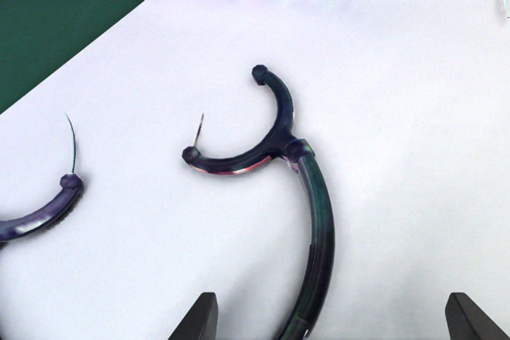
Prompt: find the forward offset of the black headband @ (x=307, y=302) from the fingertips along the gripper's axis
Give it in m. Tell me briefly.
Response: About 0.025 m, forward only.

Prompt: What's the distance between the gripper's fingertips and point (x=350, y=127), in m? Answer in a sentence.
Response: It's 0.123 m.

Prompt: lateral offset of point (x=395, y=296) from the gripper fingers, in m? Tell me briefly.
Response: 0.039 m to the right, more or less.

